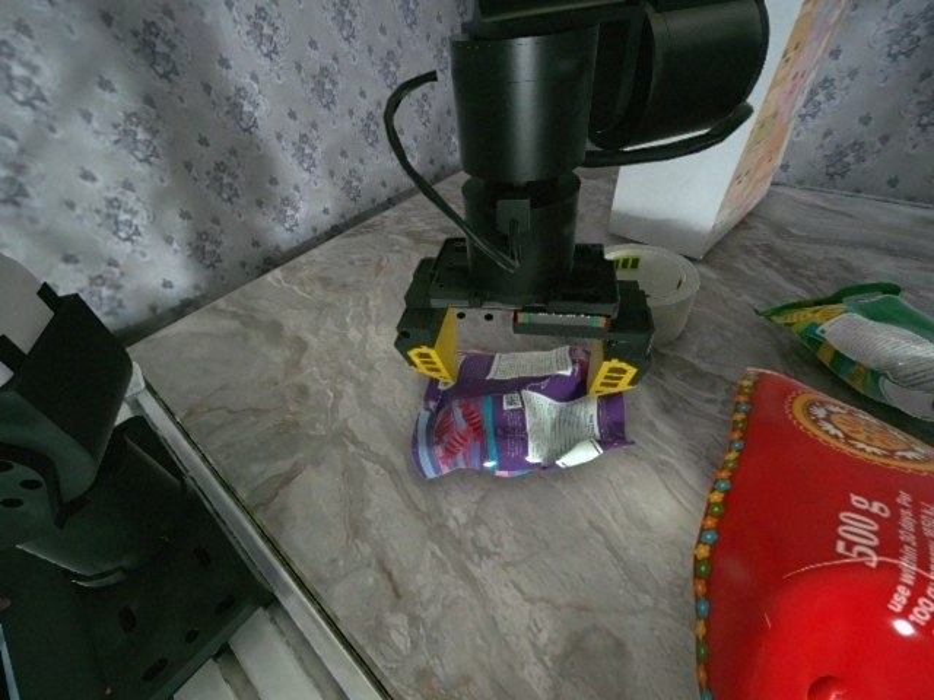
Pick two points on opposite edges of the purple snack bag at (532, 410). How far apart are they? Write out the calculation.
Physical size ≈ 14.5 cm
Endpoints: (417, 416), (624, 406)
Apparent size = √((624 - 417)² + (416 - 406)²) = 207 px
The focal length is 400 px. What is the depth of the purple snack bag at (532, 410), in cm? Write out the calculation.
Depth = focal length · physical size / apparent size = 400 · 14.5 / 207 = 28.0 cm
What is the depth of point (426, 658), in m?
0.207
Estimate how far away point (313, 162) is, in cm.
55.6
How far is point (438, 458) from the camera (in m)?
0.265
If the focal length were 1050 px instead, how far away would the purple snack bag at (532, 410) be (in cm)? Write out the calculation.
Depth = focal length · physical size / apparent size = 1050 · 14.5 / 207 = 73.6 cm
